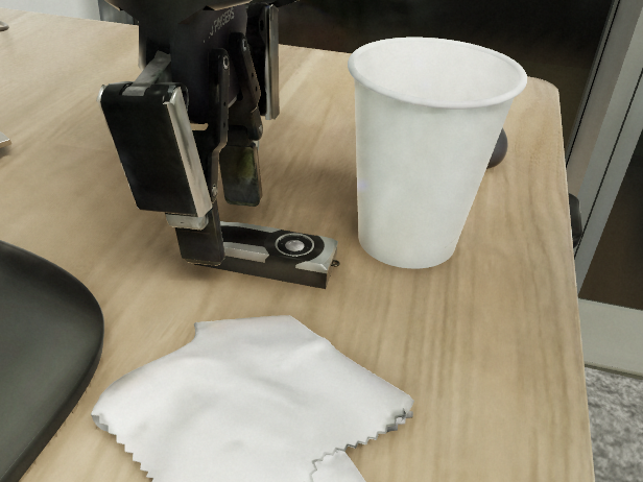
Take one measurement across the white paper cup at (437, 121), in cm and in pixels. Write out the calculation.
Real size ≈ 12.6 cm
Opposite edges: (437, 38), (437, 264)
Size in the image = 264 - 38 = 226 px
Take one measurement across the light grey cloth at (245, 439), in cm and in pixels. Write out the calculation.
Real size ≈ 10.5 cm
Opposite edges: (116, 439), (376, 439)
Size in the image = 376 - 116 = 260 px
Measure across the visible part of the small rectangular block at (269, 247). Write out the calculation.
Real size ≈ 2.9 cm
Opposite edges: (264, 277), (273, 228)
Size in the image = √((273 - 264)² + (277 - 228)²) = 50 px
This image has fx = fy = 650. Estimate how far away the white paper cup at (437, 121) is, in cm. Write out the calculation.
Distance = focal length · real size / size in the image = 650 · 12.6 / 226 = 36.2 cm
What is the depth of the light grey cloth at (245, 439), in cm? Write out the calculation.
Distance = focal length · real size / size in the image = 650 · 10.5 / 260 = 26.2 cm
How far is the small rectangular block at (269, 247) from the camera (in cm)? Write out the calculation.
Distance = focal length · real size / size in the image = 650 · 2.9 / 50 = 37.7 cm
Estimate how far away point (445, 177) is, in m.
0.33
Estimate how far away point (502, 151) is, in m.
0.46
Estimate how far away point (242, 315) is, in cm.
33.4
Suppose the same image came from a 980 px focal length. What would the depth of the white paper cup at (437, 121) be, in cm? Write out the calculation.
Distance = focal length · real size / size in the image = 980 · 12.6 / 226 = 54.6 cm
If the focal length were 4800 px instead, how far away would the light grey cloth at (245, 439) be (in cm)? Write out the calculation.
Distance = focal length · real size / size in the image = 4800 · 10.5 / 260 = 193.8 cm
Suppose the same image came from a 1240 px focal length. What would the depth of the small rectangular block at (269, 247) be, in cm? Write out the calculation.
Distance = focal length · real size / size in the image = 1240 · 2.9 / 50 = 71.9 cm
